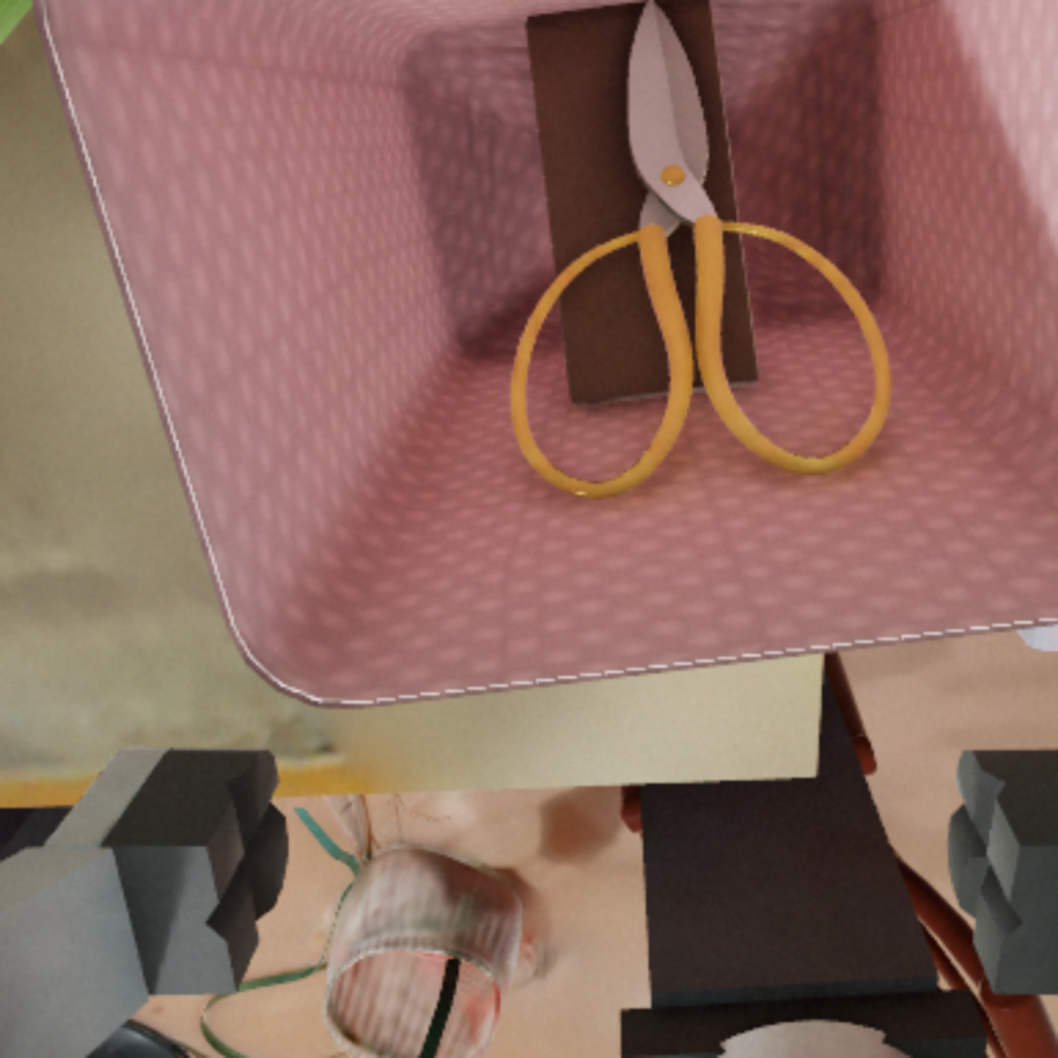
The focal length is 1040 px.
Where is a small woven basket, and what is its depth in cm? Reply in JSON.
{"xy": [386, 1004], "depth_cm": 146.3}
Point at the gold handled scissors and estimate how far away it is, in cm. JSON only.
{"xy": [663, 75], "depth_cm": 38.1}
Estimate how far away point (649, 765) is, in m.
0.552
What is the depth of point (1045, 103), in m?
0.287
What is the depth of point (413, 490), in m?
0.341
